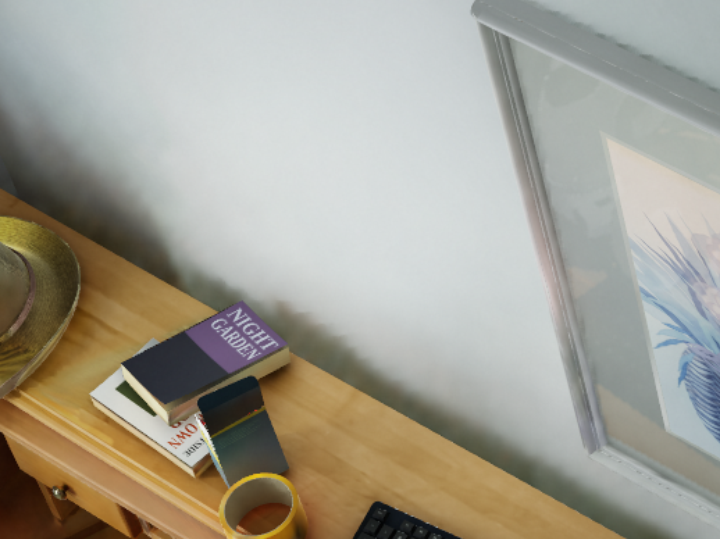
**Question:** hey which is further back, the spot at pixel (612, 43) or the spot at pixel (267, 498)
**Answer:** The spot at pixel (267, 498), it's more distant.

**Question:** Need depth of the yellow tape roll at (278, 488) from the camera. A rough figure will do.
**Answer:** Estimated at 3.8 m.

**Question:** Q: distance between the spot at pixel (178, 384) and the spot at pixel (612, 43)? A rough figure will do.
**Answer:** About 1.0 m apart.

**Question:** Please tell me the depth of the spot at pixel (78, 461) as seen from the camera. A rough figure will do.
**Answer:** Approximately 4.0 m.

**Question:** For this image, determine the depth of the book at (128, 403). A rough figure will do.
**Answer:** Approximately 3.9 m.

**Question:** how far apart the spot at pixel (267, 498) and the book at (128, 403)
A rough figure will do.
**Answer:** 0.2 m or so.

